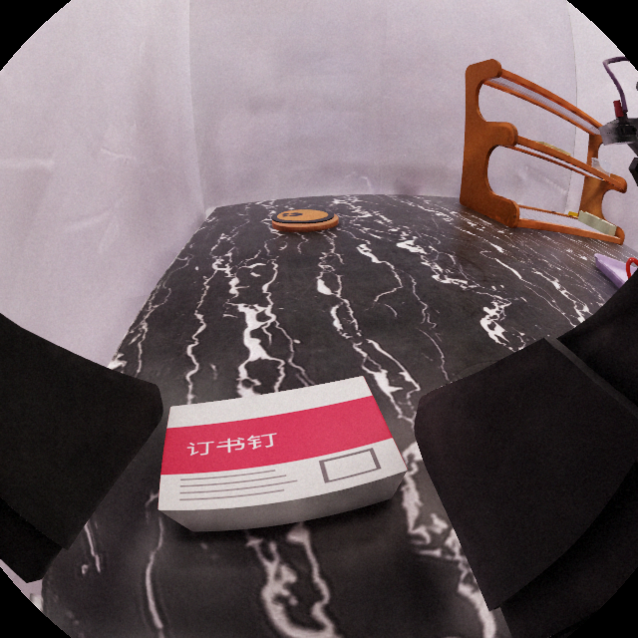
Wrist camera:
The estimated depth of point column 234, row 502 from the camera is 60 mm.
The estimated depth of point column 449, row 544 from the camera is 64 mm.
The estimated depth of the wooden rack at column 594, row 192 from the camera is 454 mm.
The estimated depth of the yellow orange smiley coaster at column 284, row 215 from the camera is 369 mm.
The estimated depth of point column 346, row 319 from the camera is 173 mm.
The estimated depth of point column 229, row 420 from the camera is 83 mm.
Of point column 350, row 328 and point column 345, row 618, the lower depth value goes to point column 345, row 618.
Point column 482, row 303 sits 184 mm from the camera.
